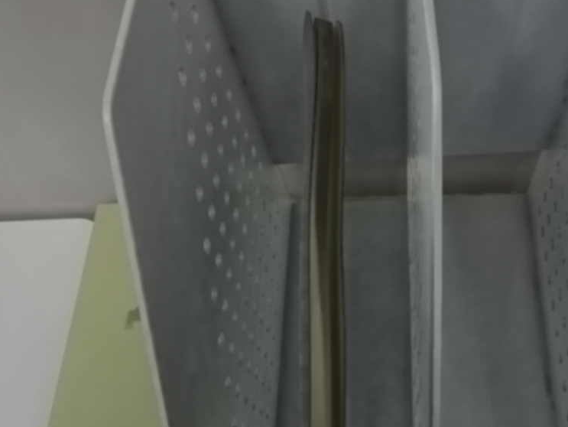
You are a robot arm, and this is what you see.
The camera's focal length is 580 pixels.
Which one is closer up, the thin book at (324, 249) or pixel (25, 110)?
Answer: thin book at (324, 249)
Is pixel (223, 252) less than 30 cm away from where the picture was taken? Answer yes or no.
Answer: yes
For this image, is the camera closer to pixel (120, 399) or not, when compared with pixel (390, 70)? Answer yes or no.
Answer: no
What's the spatial distance between pixel (223, 252) and pixel (25, 110)? (in cm) No need to be exact. Just the number.
Answer: 18
Taking depth into account, what's the distance between pixel (120, 399) and pixel (458, 51)? (in cm) No need to be exact. Just the number.
Answer: 29
